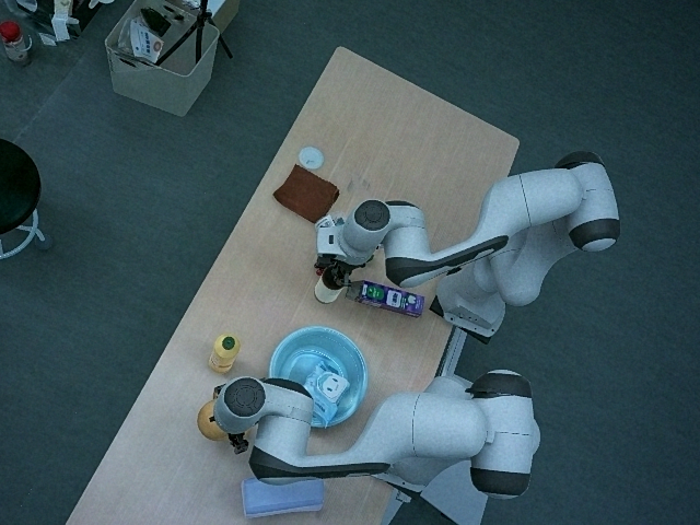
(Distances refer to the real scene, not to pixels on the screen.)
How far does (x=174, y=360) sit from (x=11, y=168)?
87.1 centimetres

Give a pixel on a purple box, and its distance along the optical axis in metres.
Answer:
(409,301), 1.910 metres

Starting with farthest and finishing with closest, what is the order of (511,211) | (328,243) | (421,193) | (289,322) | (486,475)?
(421,193), (289,322), (328,243), (511,211), (486,475)

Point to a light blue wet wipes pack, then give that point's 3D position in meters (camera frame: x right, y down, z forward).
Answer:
[318, 384], at (-0.079, 0.311, 1.682)

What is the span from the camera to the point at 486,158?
222.0cm

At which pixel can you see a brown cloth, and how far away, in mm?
(301, 185), 1989 mm

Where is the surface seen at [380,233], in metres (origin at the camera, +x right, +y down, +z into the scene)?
(0.061, -0.059, 1.336)

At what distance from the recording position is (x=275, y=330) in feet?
5.96

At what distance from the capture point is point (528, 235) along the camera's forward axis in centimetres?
157.5

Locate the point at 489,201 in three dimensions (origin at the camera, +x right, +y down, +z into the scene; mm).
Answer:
(282, -123, 1334)

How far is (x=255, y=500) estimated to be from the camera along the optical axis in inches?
60.72

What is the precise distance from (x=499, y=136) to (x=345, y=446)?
46.49 inches

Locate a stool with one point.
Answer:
(23, 199)

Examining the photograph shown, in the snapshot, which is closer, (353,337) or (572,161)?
(572,161)

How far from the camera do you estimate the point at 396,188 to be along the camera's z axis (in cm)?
208.4

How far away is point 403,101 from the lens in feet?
7.26

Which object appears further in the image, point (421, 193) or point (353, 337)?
point (421, 193)

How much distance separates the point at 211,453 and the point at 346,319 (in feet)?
1.68

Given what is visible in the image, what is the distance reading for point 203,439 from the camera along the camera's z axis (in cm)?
167.0

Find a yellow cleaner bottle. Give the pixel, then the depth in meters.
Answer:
[222, 356], 1.562 meters

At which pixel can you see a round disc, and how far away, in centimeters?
[310, 156], 203.8 centimeters

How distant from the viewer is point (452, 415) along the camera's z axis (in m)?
1.08

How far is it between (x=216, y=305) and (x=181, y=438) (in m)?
0.36
